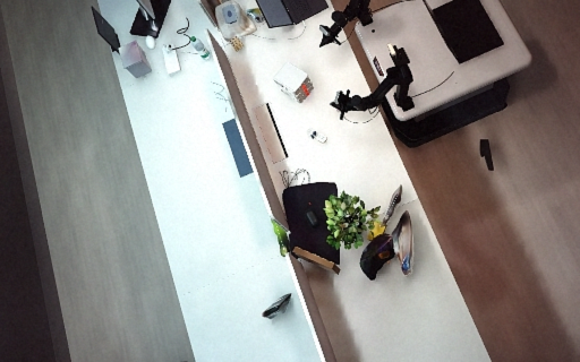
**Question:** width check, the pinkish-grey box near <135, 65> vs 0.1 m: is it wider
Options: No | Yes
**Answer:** Yes

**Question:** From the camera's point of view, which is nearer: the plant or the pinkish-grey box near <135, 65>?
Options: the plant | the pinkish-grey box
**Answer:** the plant

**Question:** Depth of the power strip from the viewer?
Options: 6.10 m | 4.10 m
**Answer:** 4.10 m

